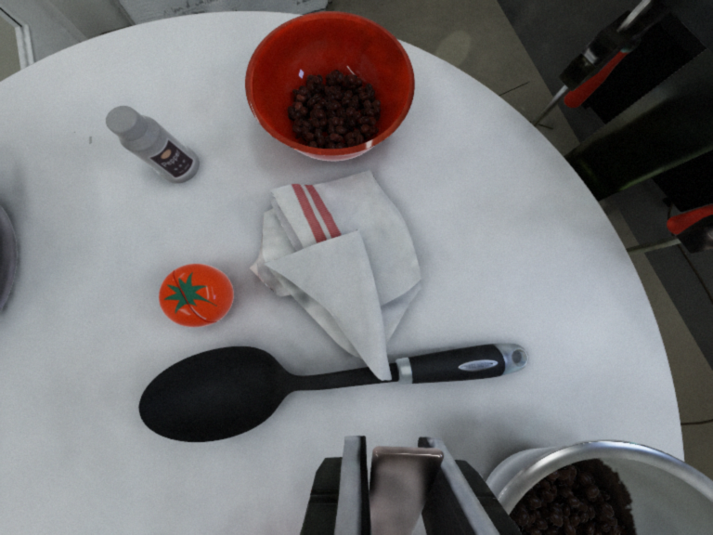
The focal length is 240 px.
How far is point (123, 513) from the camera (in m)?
0.215
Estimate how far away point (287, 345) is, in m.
0.240
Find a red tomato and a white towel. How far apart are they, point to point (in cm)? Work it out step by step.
Red tomato: pixel (188, 287), depth ≈ 20.8 cm
White towel: pixel (361, 255), depth ≈ 18.8 cm
Difference in the image plane ≈ 15.2 cm
Depth difference = 20.8 - 18.8 = 2.0 cm
Distance = √(difference in the image plane² + depth difference²) = √(15.2² + 2.0²) = 15.3 cm
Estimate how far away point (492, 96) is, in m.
0.291
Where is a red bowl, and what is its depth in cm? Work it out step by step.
Pixel: (325, 30)
Opposite edges: (257, 46), (403, 120)
Size in the image = √((403 - 257)² + (120 - 46)²) = 164 px
Actual size ≈ 16.3 cm
Distance = focal length × actual size / size in the image = 240 × 16.3 / 164 = 23.9 cm
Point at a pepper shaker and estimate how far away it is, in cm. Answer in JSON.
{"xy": [126, 121], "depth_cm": 20.3}
